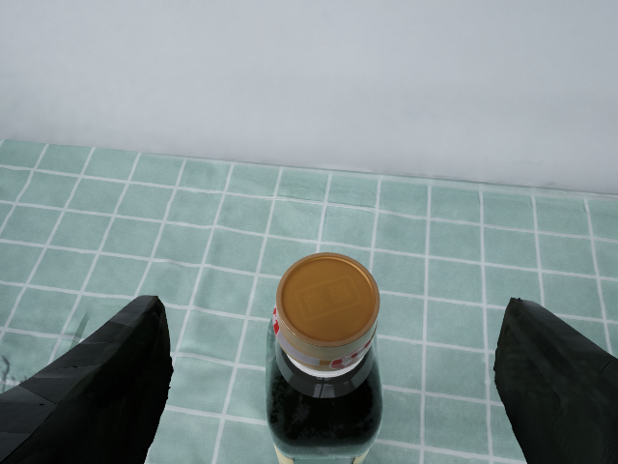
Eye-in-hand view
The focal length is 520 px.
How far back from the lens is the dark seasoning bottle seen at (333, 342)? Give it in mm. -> 151 millimeters.
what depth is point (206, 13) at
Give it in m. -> Point (206, 13) sits about 0.377 meters away.
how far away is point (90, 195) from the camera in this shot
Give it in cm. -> It's roughly 48.3 centimeters from the lens.
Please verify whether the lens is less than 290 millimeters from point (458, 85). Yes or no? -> no
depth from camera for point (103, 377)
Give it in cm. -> About 8.2 centimeters from the camera.
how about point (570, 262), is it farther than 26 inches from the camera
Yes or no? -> no
